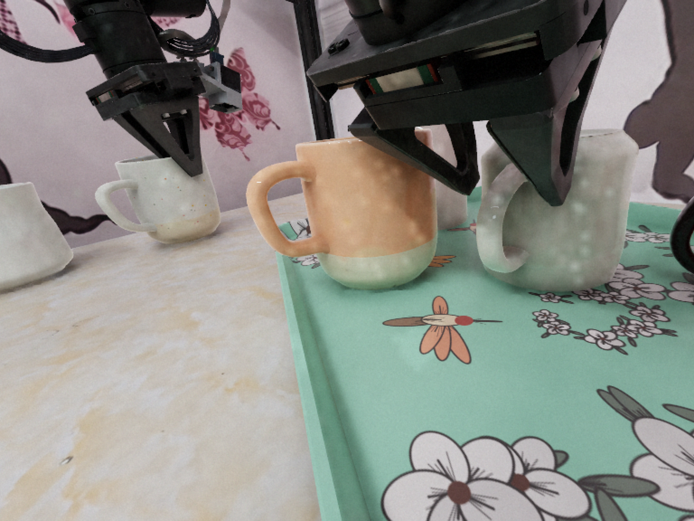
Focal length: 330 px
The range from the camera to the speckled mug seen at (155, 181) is 38.3 cm.
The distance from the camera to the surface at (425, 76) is 10.1 cm.
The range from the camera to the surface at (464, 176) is 17.8 cm.
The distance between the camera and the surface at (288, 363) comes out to 17.0 cm.
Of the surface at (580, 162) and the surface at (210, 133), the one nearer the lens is the surface at (580, 162).
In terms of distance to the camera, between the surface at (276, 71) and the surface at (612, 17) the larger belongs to the surface at (276, 71).
